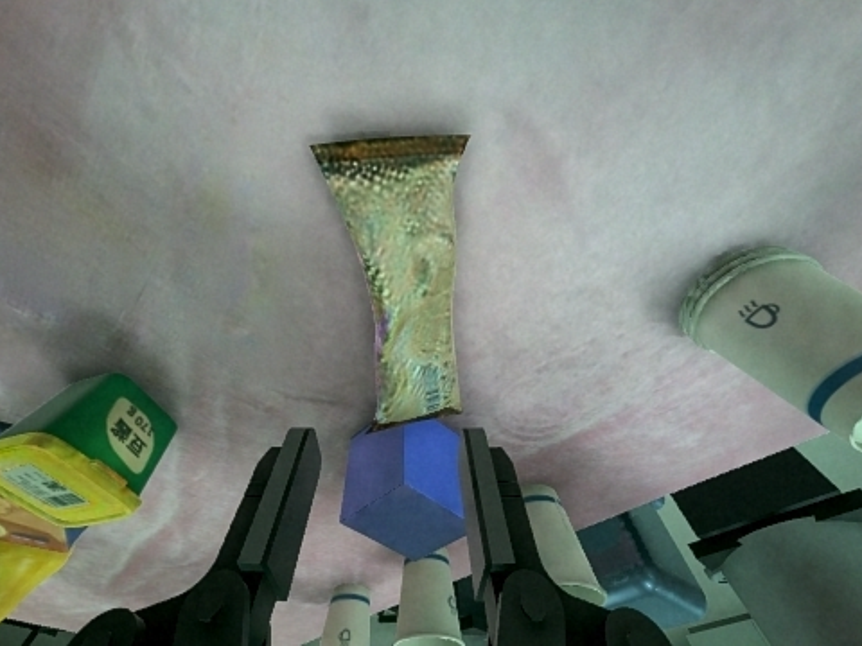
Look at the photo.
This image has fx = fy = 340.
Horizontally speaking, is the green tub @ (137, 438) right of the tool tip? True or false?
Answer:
false
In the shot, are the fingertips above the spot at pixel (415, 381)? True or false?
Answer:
false
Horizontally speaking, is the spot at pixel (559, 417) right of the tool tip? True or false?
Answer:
true
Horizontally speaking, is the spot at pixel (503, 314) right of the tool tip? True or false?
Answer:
true
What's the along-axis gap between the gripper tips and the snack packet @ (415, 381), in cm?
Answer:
8.5 cm
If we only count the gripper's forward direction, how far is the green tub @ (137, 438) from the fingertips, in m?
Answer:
0.093 m
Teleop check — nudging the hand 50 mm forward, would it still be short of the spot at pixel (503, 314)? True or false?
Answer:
true
